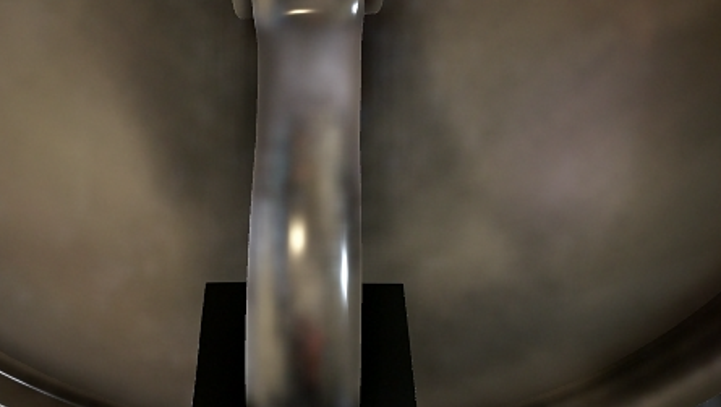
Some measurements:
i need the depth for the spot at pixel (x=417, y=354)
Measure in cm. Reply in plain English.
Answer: Seen from the camera, the spot at pixel (x=417, y=354) lies at a depth of 13.8 centimeters.
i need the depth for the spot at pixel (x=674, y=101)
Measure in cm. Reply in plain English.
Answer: Seen from the camera, the spot at pixel (x=674, y=101) lies at a depth of 10.6 centimeters.
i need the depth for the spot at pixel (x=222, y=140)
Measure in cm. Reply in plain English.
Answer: Seen from the camera, the spot at pixel (x=222, y=140) lies at a depth of 10.0 centimeters.
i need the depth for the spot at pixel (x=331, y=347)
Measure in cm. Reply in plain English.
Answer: Seen from the camera, the spot at pixel (x=331, y=347) lies at a depth of 7.3 centimeters.
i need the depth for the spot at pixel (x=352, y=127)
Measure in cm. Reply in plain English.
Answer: Seen from the camera, the spot at pixel (x=352, y=127) lies at a depth of 7.9 centimeters.
